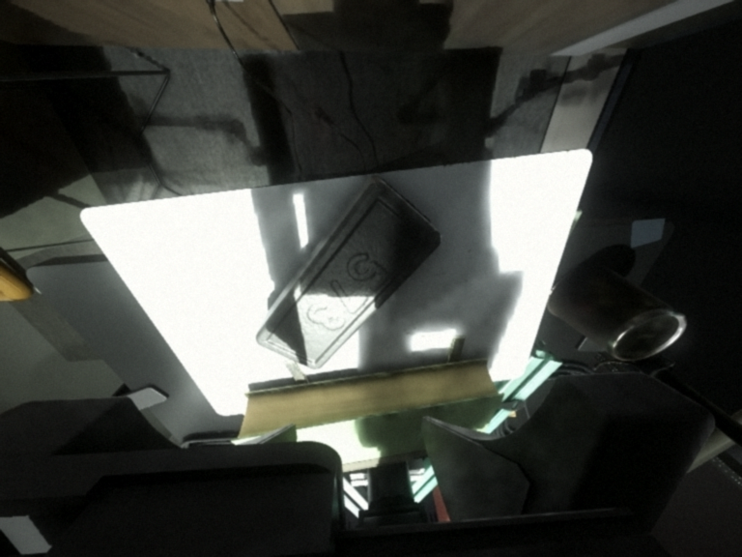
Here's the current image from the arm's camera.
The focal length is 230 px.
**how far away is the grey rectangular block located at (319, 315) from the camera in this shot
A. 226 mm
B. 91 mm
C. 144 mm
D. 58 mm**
C

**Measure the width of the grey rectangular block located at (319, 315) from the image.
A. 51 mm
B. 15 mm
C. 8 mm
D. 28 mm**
A

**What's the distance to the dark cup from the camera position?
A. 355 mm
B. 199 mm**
B

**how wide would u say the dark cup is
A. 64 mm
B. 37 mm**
A

